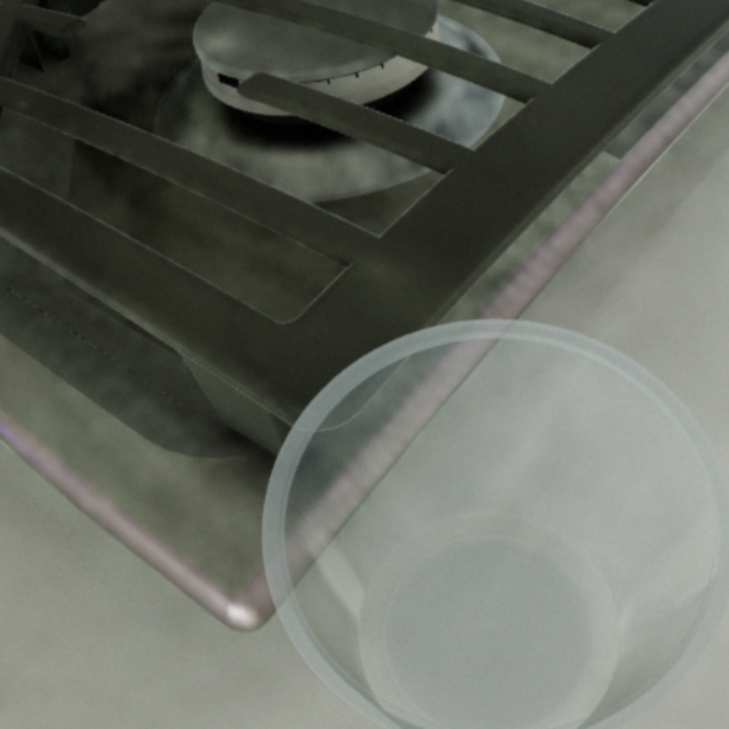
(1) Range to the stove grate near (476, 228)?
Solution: 17 centimetres
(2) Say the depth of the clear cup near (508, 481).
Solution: 17 centimetres
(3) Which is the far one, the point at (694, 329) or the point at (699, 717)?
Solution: the point at (694, 329)
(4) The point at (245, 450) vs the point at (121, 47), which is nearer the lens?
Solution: the point at (245, 450)
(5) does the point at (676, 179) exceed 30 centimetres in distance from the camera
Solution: no
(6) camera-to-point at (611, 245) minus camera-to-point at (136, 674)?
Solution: 6 centimetres
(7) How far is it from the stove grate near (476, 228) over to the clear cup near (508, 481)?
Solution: 5 centimetres
